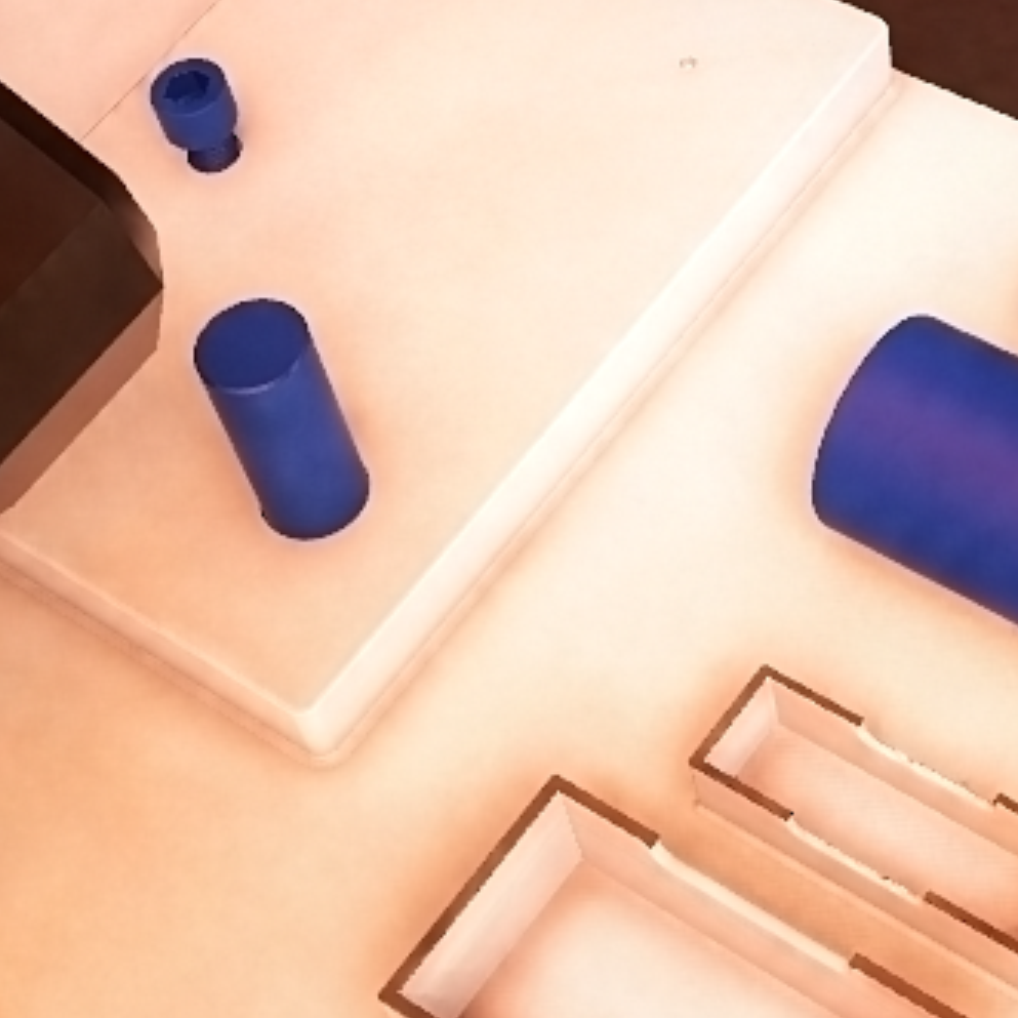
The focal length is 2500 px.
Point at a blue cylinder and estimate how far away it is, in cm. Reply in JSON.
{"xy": [238, 349], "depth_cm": 34.0}
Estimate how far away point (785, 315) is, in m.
0.389
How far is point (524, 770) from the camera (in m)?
0.357
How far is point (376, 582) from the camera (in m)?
0.361
